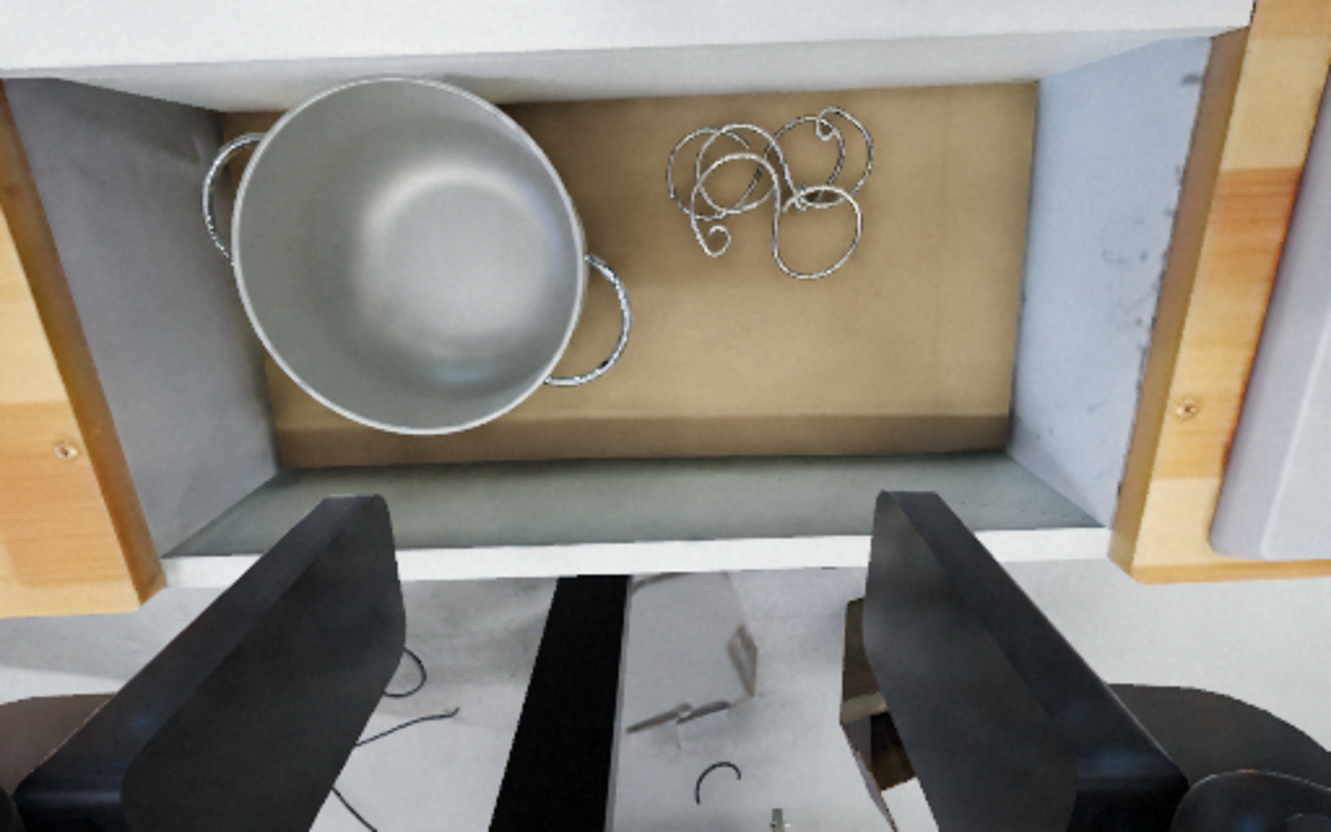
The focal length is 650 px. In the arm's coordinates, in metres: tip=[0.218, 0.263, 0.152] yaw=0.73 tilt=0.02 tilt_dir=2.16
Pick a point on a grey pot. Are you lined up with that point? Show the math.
Grey pot: at (451, 305)
Spot straight below the gripper: (655, 300)
Gap right in the image ≈ -0.088 m
Gap up in the image ≈ -0.003 m
Image right, in the arm's axes = (cos(yaw), sin(yaw)) = (cos(0.73), sin(0.73)) = (0.745, 0.667)
Image up, in the arm's axes = (-sin(yaw), cos(yaw)) = (-0.667, 0.745)
Move = gap right × image right + gap up × image up = -0.088 × (0.745, 0.667) + (-0.003) × (-0.667, 0.745) = (-0.064, -0.061) m
Target = tip + move = (0.218, 0.263) + (-0.064, -0.061) = (0.154, 0.202) m
Length of the move = √((-0.064)² + (-0.061)²) = 0.088 m
Lined up (within 0.02 m)? 0.088 ≥ 0.02, so no
